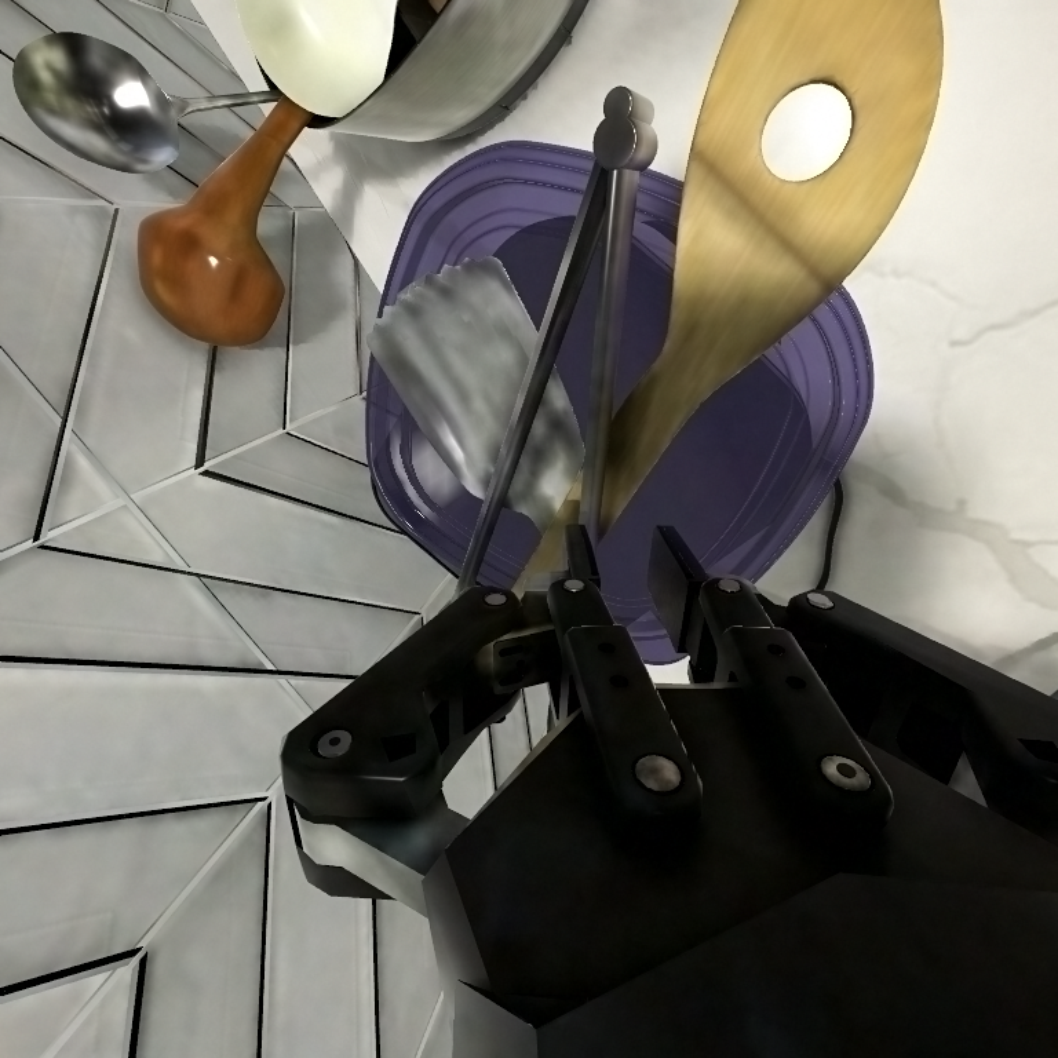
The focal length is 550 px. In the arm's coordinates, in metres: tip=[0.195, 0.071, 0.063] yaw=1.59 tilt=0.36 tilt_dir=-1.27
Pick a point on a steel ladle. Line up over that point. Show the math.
Steel ladle: pixel (95, 117)
Spot straight below the gripper: (639, 491)
Error right in the picture ≈ -0.298 m
Error up in the picture ≈ 0.130 m
Picture right, in the arm's axes = (cos(yaw), sin(yaw)) = (cos(1.59), sin(1.59)) = (-0.019, 1.000)
Picture up, in the arm's axes = (-sin(yaw), cos(yaw)) = (-1.000, -0.019)
Move = error right × picture right + error up × picture up = -0.298 × (-0.019, 1.000) + 0.130 × (-1.000, -0.019) = (-0.124, -0.300) m
Target = tip + move = (0.195, 0.071) + (-0.124, -0.300) = (0.071, -0.229) m
Length of the move = √((-0.124)² + (-0.300)²) = 0.325 m
Lined up to begin with (within 0.02 m)? 0.325 ≥ 0.02, so no
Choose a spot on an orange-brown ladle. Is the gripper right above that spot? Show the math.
Orange-brown ladle: pixel (214, 301)
Spot straight below the gripper: (639, 491)
Error right in the picture ≈ -0.239 m
Error up in the picture ≈ 0.049 m
Picture right, in the arm's axes = (cos(yaw), sin(yaw)) = (cos(1.59), sin(1.59)) = (-0.019, 1.000)
Picture up, in the arm's axes = (-sin(yaw), cos(yaw)) = (-1.000, -0.019)
Move = error right × picture right + error up × picture up = -0.239 × (-0.019, 1.000) + 0.049 × (-1.000, -0.019) = (-0.044, -0.240) m
Target = tip + move = (0.195, 0.071) + (-0.044, -0.240) = (0.151, -0.169) m
Length of the move = √((-0.044)² + (-0.240)²) = 0.244 m
Lined up (within 0.02 m)? 0.244 ≥ 0.02, so no
